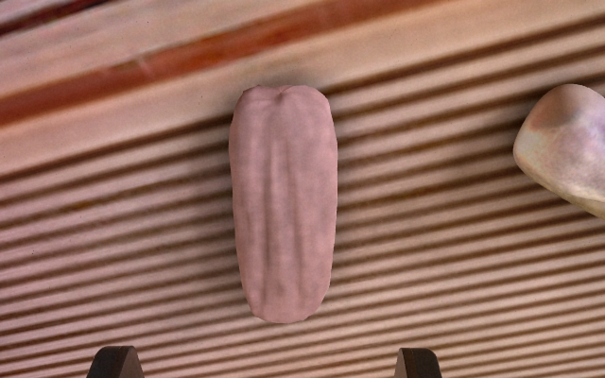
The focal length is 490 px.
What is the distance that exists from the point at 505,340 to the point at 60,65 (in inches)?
7.43

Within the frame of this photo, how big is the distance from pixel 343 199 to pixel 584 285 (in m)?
0.099

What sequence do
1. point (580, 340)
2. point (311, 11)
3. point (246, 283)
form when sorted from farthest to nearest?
point (580, 340) > point (246, 283) > point (311, 11)

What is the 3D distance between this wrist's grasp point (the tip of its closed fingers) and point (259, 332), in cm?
9.5

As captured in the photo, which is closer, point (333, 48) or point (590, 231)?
point (333, 48)

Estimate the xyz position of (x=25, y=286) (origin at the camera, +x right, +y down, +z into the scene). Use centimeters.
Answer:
(-10.4, 3.7, 18.2)

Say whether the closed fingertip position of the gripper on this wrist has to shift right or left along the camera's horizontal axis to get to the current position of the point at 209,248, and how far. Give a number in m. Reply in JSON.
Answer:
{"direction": "left", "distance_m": 0.025}

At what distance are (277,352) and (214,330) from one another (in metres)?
0.029

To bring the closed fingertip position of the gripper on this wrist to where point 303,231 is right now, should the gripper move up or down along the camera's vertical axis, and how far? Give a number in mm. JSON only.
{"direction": "up", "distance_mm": 25}

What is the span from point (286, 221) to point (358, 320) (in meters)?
0.076

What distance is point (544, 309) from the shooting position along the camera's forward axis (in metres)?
0.187

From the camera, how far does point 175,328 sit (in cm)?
19.6

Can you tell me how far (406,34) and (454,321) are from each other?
119 millimetres

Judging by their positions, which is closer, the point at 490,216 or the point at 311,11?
the point at 311,11

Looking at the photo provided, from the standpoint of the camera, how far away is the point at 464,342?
0.200 metres

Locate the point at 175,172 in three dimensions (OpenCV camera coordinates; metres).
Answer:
(-0.039, -0.005, 0.151)

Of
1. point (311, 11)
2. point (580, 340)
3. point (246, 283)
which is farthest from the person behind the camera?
point (580, 340)

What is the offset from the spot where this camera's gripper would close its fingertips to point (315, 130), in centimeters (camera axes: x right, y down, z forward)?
(1.0, -5.1, 1.5)

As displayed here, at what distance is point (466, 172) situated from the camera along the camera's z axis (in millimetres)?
150

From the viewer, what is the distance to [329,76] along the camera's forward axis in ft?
0.431

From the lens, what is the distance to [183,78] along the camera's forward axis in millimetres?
132

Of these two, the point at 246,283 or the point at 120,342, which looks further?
the point at 120,342

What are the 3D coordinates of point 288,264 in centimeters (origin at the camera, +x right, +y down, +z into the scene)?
(-0.4, 2.2, 14.5)

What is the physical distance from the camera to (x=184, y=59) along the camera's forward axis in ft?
0.423

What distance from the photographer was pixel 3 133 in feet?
0.470

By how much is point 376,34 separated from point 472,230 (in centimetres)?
7.6

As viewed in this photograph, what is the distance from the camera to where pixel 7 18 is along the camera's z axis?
123mm
